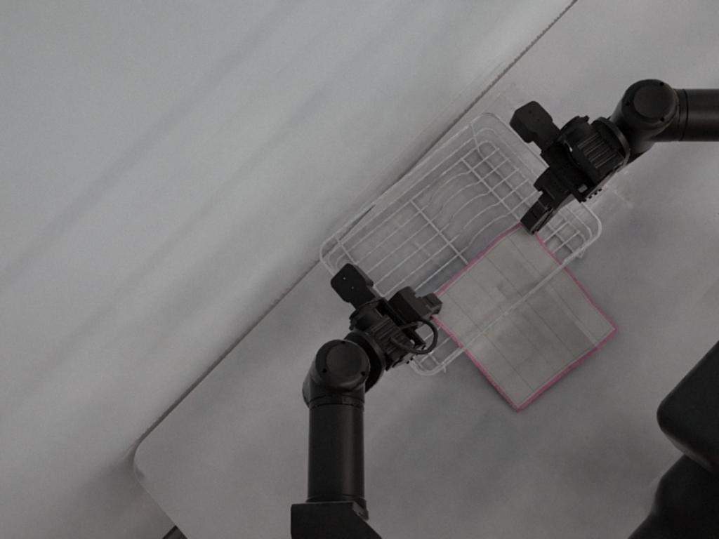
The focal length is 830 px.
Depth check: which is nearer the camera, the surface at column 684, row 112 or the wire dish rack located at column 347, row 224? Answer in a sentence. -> Of the surface at column 684, row 112 and the wire dish rack located at column 347, row 224, the camera is closer to the surface at column 684, row 112.
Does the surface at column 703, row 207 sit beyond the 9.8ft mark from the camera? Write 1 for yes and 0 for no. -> 0
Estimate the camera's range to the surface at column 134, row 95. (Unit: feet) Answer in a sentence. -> The range from the camera to the surface at column 134, row 95 is 2.8ft.
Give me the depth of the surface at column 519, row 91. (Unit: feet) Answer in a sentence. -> The picture puts the surface at column 519, row 91 at a depth of 5.2ft.
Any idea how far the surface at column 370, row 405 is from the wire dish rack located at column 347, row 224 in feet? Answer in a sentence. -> The distance from the surface at column 370, row 405 to the wire dish rack located at column 347, row 224 is 1.1ft.
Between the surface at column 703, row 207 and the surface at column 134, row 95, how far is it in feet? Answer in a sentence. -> The surface at column 703, row 207 lies at a distance from the surface at column 134, row 95 of about 3.4ft.
